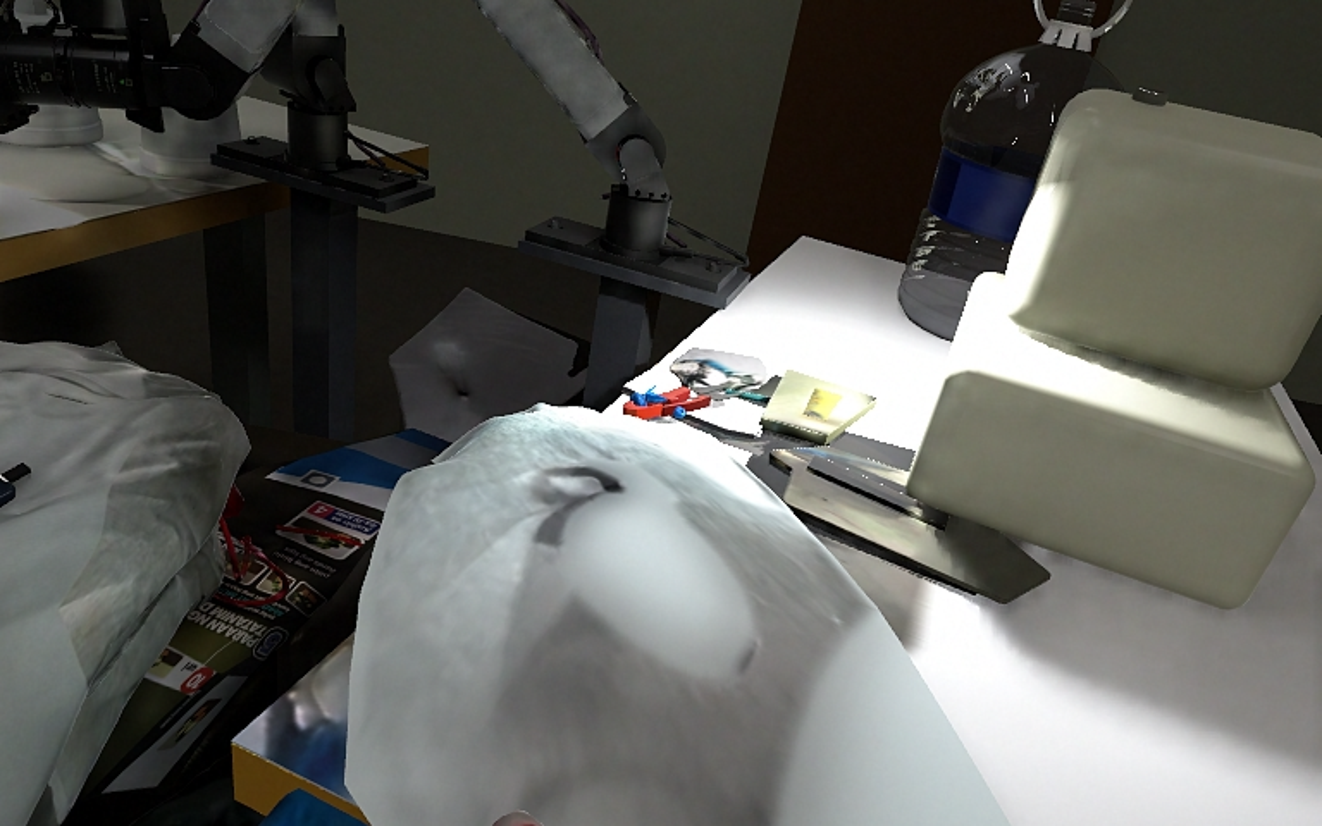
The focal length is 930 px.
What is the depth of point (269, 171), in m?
1.010
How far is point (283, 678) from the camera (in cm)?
83.5
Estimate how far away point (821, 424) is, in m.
0.701
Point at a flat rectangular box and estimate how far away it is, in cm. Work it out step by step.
Position in the image: (784, 422)
Opposite edges: (771, 397), (853, 423)
Apparent span = √((853 − 771)² + (423 − 397)²) = 86 px
True span ≈ 6.7 cm
Depth = focal length × true span ÷ apparent span = 930 × 6.7 ÷ 86 = 72.5 cm
